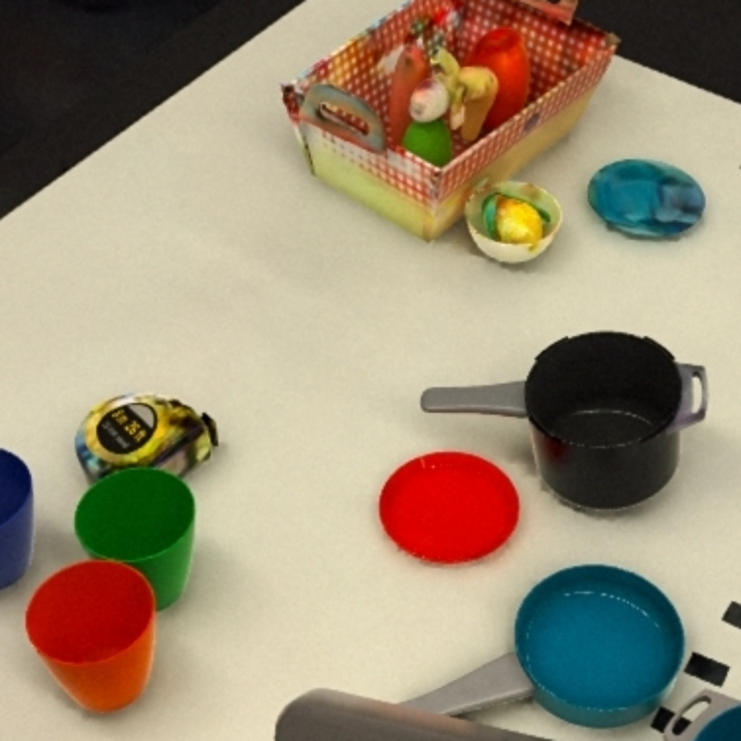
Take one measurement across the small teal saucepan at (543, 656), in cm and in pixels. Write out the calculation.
Actual size ≈ 9.1 cm
Edges: (539, 705), (551, 574)
Apparent size = √((551 - 539)² + (705 - 574)²) = 132 px
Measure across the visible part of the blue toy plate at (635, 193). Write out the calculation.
Actual size ≈ 10.6 cm
Edges: (587, 197), (705, 197)
Apparent size = 705 - 587 = 118 px
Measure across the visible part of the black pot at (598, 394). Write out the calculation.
Actual size ≈ 10.8 cm
Edges: (534, 459), (604, 330)
Apparent size = √((604 - 534)² + (459 - 330)²) = 147 px
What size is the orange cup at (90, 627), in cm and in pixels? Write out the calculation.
Actual size ≈ 9.3 cm
Edges: (90, 560), (90, 709)
Apparent size = 709 - 560 = 149 px
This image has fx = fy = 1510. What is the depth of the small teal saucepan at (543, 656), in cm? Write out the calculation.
Distance from the camera = focal length · actual size / apparent size = 1510 · 9.1 / 132 = 104.1 cm
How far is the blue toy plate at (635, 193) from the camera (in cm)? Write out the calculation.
Distance from the camera = focal length · actual size / apparent size = 1510 · 10.6 / 118 = 135.6 cm
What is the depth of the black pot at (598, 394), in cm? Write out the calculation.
Distance from the camera = focal length · actual size / apparent size = 1510 · 10.8 / 147 = 110.9 cm
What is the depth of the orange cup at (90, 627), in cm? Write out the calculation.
Distance from the camera = focal length · actual size / apparent size = 1510 · 9.3 / 149 = 94.2 cm
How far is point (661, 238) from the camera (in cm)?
132.0
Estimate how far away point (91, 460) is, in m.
1.063
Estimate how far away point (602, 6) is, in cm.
295.7
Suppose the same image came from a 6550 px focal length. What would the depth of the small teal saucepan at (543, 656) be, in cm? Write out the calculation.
Distance from the camera = focal length · actual size / apparent size = 6550 · 9.1 / 132 = 451.6 cm
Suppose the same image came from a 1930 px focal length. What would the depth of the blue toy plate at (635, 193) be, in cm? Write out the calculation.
Distance from the camera = focal length · actual size / apparent size = 1930 · 10.6 / 118 = 173.4 cm
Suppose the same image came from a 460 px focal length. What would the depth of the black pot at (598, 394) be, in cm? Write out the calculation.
Distance from the camera = focal length · actual size / apparent size = 460 · 10.8 / 147 = 33.8 cm
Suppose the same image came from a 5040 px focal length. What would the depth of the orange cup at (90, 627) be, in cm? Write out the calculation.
Distance from the camera = focal length · actual size / apparent size = 5040 · 9.3 / 149 = 314.6 cm
